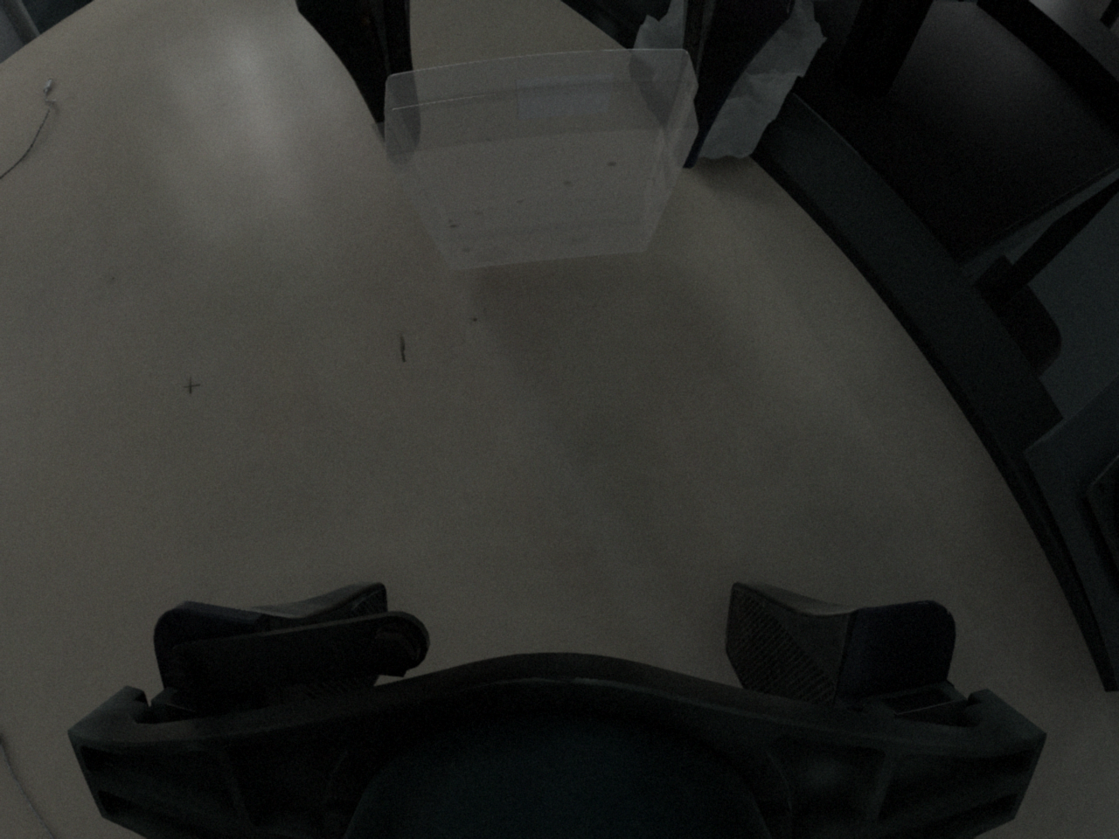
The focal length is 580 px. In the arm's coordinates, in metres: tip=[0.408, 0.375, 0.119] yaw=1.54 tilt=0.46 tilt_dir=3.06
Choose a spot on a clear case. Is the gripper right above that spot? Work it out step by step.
Clear case: at (487, 199)
Going straight down, the gripper lands at: (556, 629)
Gap right in the image ≈ -0.023 m
Gap up in the image ≈ 0.129 m
Image right, in the arm's axes = (cos(yaw), sin(yaw)) = (cos(1.54), sin(1.54)) = (0.031, 1.000)
Image up, in the arm's axes = (-sin(yaw), cos(yaw)) = (-1.000, 0.031)
Move = gap right * image right + gap up * image up = -0.023 * (0.031, 1.000) + 0.129 * (-1.000, 0.031) = (-0.130, -0.019) m
New position = tip + move = (0.408, 0.375) + (-0.130, -0.019) = (0.278, 0.356) m
Length of the move = sqrt((-0.130)^2 + (-0.019)^2) = 0.131 m
Lined up (within 0.02 m)? 0.131 >= 0.02, so no
